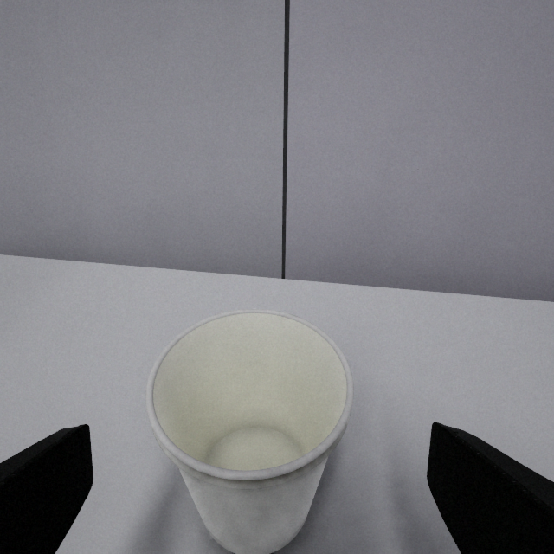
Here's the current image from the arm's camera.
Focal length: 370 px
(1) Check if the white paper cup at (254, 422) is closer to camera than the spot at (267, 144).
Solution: Yes.
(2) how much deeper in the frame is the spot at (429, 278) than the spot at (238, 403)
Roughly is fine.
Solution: 0.19 m.
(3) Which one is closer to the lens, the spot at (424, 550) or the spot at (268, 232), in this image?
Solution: The spot at (424, 550).
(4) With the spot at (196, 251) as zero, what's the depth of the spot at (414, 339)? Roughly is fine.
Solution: -0.11 m.
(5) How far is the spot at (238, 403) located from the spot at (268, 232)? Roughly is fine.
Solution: 0.21 m.
